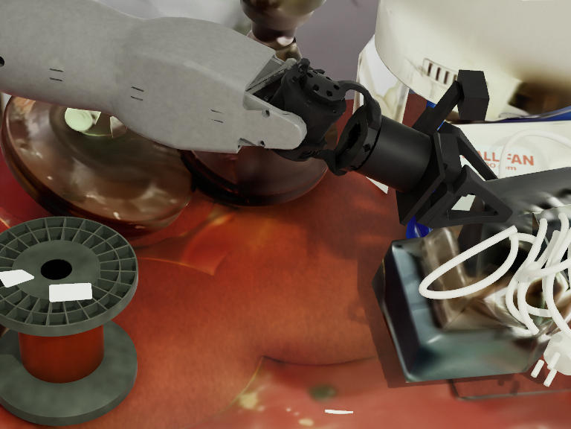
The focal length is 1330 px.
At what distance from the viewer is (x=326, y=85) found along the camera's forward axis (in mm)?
1156

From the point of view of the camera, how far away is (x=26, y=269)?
1.212 metres

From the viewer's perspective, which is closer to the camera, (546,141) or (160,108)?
(160,108)

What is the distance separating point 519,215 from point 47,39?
1.503ft

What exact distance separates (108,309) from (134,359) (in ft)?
0.398

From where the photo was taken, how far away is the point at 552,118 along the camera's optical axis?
1.337m

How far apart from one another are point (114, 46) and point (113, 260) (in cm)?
20.0

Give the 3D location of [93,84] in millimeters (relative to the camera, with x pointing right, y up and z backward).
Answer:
(-169, 114, -1175)

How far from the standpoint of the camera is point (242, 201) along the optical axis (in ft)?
4.870

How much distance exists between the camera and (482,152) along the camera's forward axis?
1341 millimetres

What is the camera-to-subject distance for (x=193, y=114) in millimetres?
1158

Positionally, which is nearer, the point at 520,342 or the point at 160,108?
the point at 160,108

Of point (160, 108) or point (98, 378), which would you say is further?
point (98, 378)

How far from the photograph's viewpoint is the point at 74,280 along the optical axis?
3.954 feet

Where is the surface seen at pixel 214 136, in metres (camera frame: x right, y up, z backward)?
(-0.062, 0.068, -1.163)

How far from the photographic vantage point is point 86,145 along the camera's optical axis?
139.3 cm

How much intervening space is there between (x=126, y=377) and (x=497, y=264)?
369 mm

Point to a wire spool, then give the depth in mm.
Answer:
[77,355], 1239 mm
